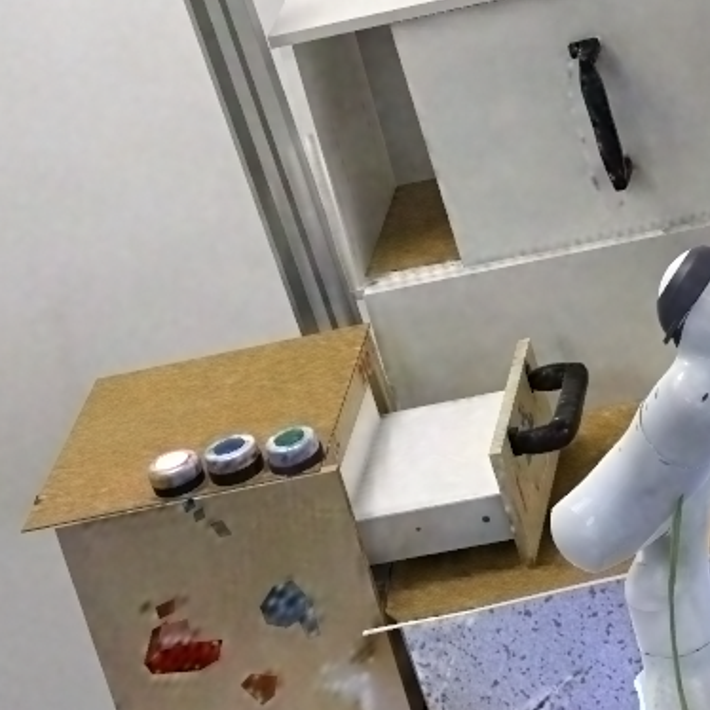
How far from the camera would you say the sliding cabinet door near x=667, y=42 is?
4.47 meters
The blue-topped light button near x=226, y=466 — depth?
4.33 meters
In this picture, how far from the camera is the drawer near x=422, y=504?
4.38 meters
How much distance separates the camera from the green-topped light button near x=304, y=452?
4.31 meters
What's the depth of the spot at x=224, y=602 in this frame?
4.42 meters
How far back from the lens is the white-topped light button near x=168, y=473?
4.35 meters
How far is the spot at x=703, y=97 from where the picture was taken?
4.50 meters
